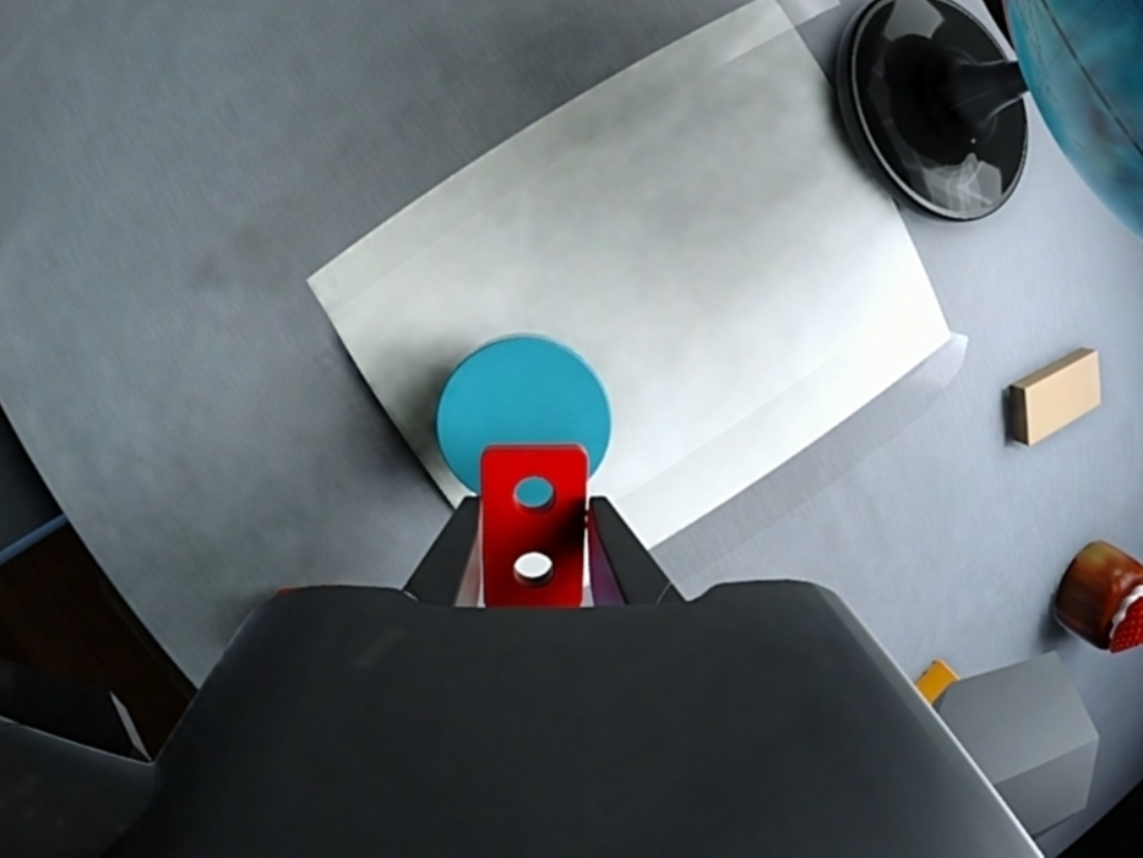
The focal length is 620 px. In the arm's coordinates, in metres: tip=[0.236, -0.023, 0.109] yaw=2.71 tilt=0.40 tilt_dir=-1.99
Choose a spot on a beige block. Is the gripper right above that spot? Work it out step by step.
Beige block: at (1071, 384)
Where the gripper would land: (525, 468)
Error right in the picture ≈ 0.252 m
Error up in the picture ≈ 0.019 m
Picture right, in the arm's axes = (cos(yaw), sin(yaw)) = (cos(2.71), sin(2.71)) = (-0.908, 0.418)
Picture up, in the arm's axes = (-sin(yaw), cos(yaw)) = (-0.418, -0.908)
Move = error right × picture right + error up × picture up = 0.252 × (-0.908, 0.418) + 0.019 × (-0.418, -0.908) = (-0.237, 0.088) m
New position = tip + move = (0.236, -0.023) + (-0.237, 0.088) = (-0.001, 0.065) m
Length of the move = √((-0.237)² + 0.088²) = 0.253 m
Lined up (within 0.02 m)? 0.253 ≥ 0.02, so no
